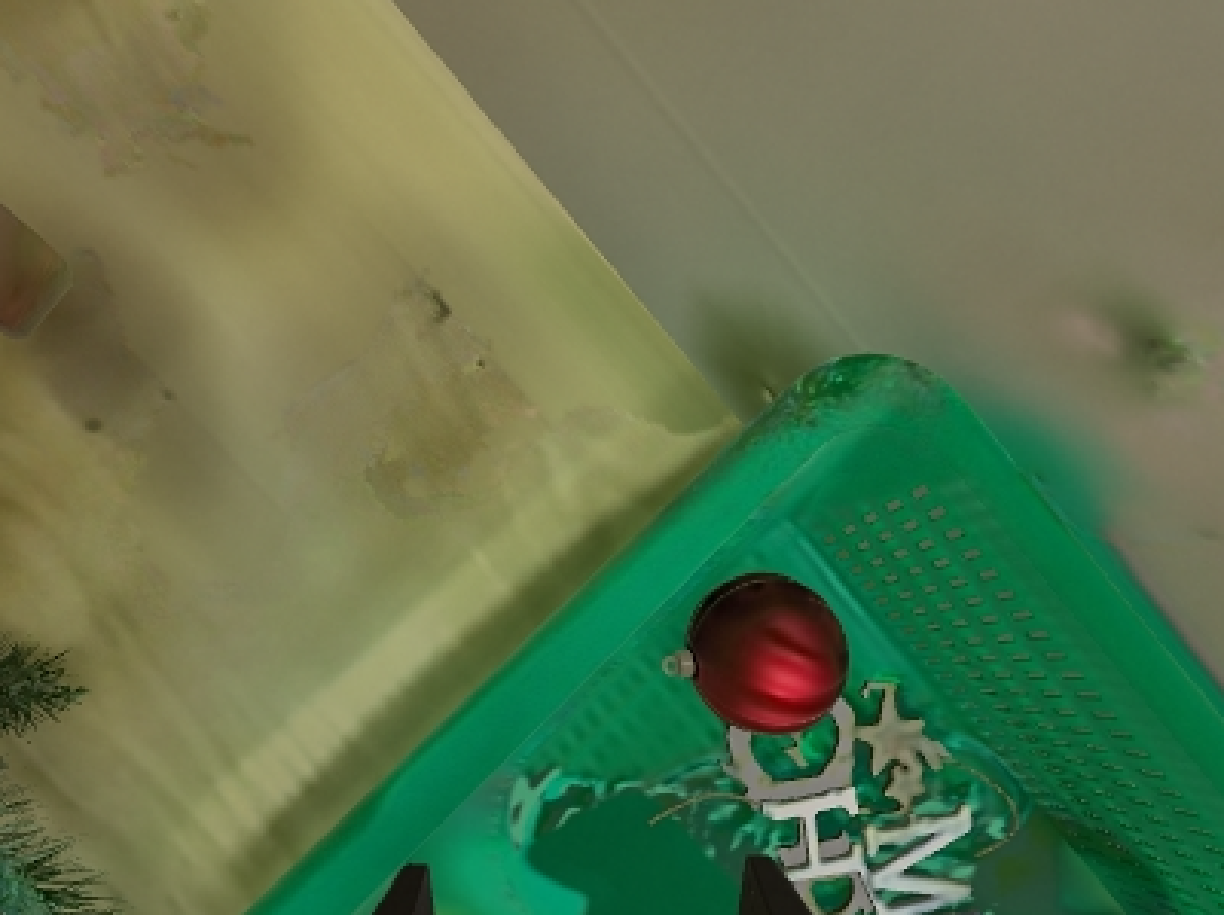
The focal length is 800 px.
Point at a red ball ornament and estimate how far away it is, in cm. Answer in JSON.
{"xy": [755, 684], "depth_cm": 24.8}
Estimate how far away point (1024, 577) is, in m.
0.237
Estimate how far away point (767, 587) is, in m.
0.261
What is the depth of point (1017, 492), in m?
0.228
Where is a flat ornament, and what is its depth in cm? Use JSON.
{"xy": [901, 736], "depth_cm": 30.8}
